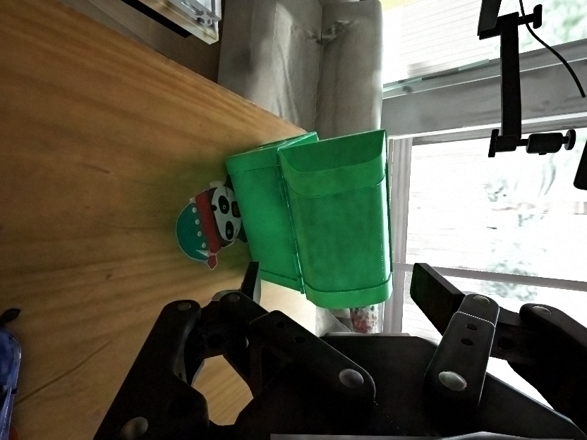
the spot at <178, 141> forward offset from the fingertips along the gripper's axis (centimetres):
6.1
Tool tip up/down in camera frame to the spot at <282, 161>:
up
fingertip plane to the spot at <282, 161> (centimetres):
5.0
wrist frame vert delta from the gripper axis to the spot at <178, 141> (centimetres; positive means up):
7.5
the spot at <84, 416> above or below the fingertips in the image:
below
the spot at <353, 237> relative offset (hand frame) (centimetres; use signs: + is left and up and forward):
-1.8, 1.0, 2.6
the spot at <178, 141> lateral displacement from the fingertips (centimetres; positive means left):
10.9
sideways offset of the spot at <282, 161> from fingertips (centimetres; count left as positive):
3.1
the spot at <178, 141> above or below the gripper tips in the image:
above
